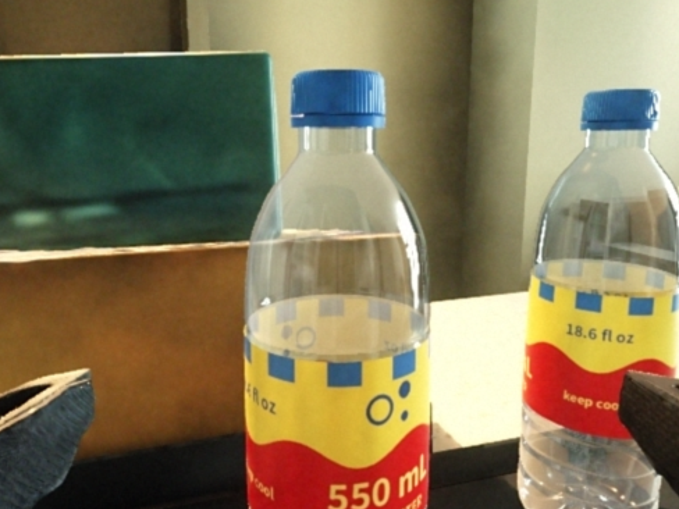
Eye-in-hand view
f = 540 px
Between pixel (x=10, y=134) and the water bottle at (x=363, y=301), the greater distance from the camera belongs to pixel (x=10, y=134).
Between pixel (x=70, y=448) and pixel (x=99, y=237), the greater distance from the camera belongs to pixel (x=99, y=237).
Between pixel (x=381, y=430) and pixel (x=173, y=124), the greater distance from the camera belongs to pixel (x=173, y=124).
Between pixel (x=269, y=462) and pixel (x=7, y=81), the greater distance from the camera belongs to pixel (x=7, y=81).
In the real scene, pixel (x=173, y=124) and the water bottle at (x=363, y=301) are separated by 20.3 centimetres, point to point.
